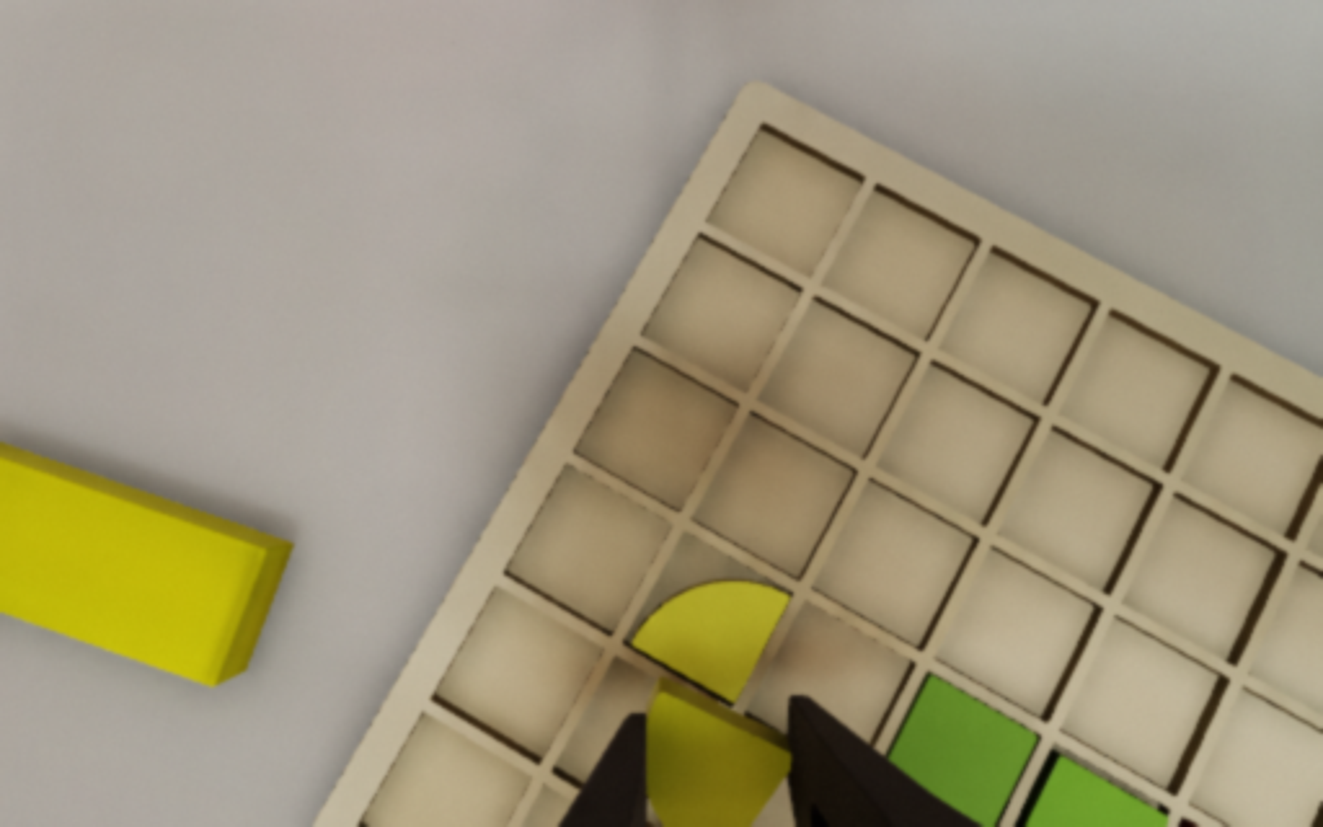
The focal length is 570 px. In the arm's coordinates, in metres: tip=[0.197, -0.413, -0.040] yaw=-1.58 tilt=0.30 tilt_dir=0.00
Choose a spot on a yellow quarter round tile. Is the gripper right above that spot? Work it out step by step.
Yellow quarter round tile: pixel (727, 652)
Spot straight below the gripper: (704, 678)
Gap right in the image ≈ 0.005 m
Gap up in the image ≈ 0.005 m
Image right, in the arm's axes = (cos(yaw), sin(yaw)) = (cos(-1.58), sin(-1.58)) = (-0.009, -1.000)
Image up, in the arm's axes = (-sin(yaw), cos(yaw)) = (1.000, -0.009)
Move = gap right × image right + gap up × image up = 0.005 × (-0.009, -1.000) + 0.005 × (1.000, -0.009) = (0.005, -0.005) m
Goal = tip + move = (0.197, -0.413) + (0.005, -0.005) = (0.202, -0.418) m
Distance to move = √(0.005² + (-0.005)²) = 0.007 m
Lined up (within 0.02 m)? 0.007 < 0.02, so yes
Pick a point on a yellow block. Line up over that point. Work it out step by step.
Yellow block: pixel (174, 606)
Spot straight below the gripper: (704, 678)
Gap right in the image ≈ -0.109 m
Gap up in the image ≈ 0.015 m
Image right, in the arm's axes = (cos(yaw), sin(yaw)) = (cos(-1.58), sin(-1.58)) = (-0.009, -1.000)
Image up, in the arm's axes = (-sin(yaw), cos(yaw)) = (1.000, -0.009)
Move = gap right × image right + gap up × image up = -0.109 × (-0.009, -1.000) + 0.015 × (1.000, -0.009) = (0.016, 0.109) m
Goal = tip + move = (0.197, -0.413) + (0.016, 0.109) = (0.213, -0.304) m
Distance to move = √(0.016² + 0.109²) = 0.110 m
Already lined up (within 0.02 m)? 0.110 ≥ 0.02, so no
